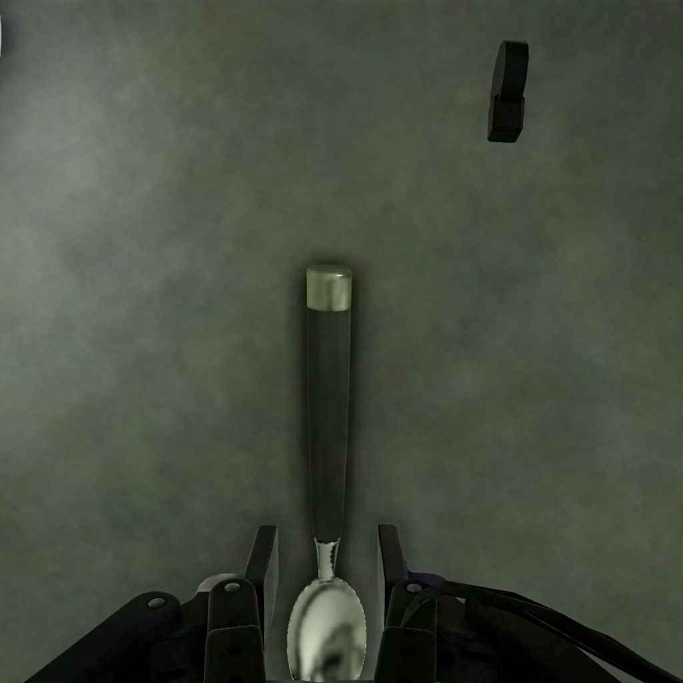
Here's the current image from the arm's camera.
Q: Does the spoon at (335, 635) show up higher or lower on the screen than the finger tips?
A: In the picture, the spoon at (335, 635) appears lower than the finger tips.
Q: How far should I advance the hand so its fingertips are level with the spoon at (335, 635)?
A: 0.014 m forward.
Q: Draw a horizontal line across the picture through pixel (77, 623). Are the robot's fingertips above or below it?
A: In the picture, the robot's fingertips are above pixel (77, 623).
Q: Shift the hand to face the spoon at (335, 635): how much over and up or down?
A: Move the gripper 0.003 m to the right and 0.041 m down.
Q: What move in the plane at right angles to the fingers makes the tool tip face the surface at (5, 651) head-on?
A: Move 0.125 m to the left and 0.049 m down to align with the surface at (5, 651).
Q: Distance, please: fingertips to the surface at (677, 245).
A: I estimate 0.163 m.
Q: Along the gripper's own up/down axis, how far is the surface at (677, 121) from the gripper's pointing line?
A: 0.148 m up in the tool frame.
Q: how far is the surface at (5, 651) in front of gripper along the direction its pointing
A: Approximately 0.016 m.
